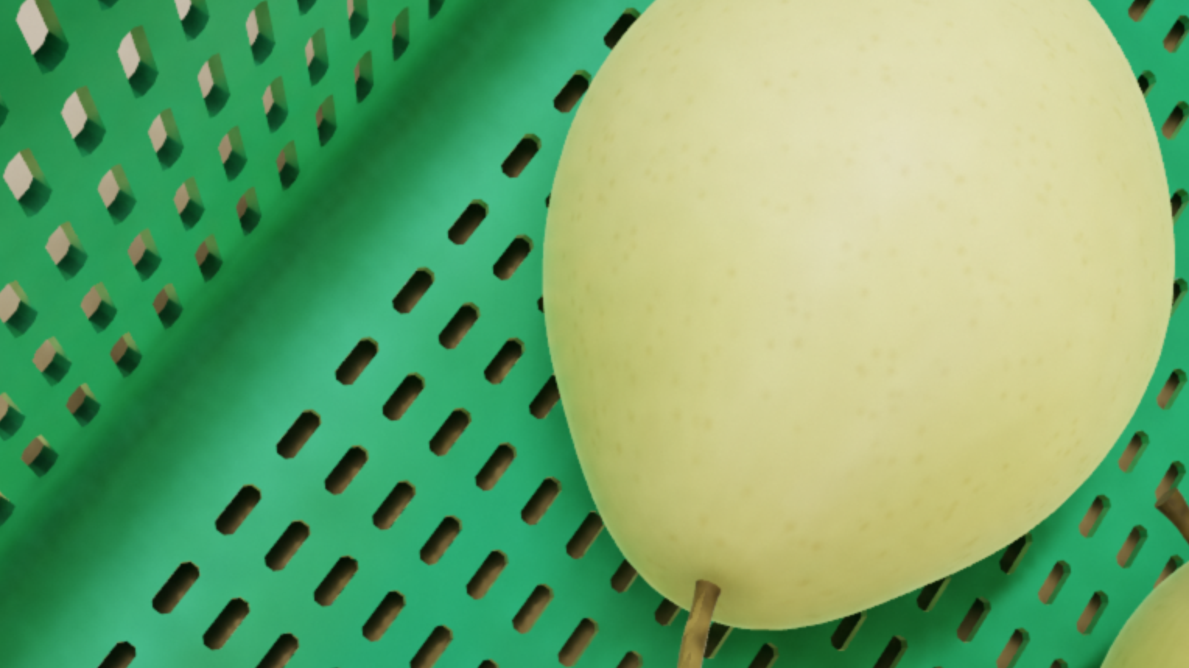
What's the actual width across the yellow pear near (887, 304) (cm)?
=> 7.4cm.
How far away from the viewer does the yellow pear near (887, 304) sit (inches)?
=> 7.0in.
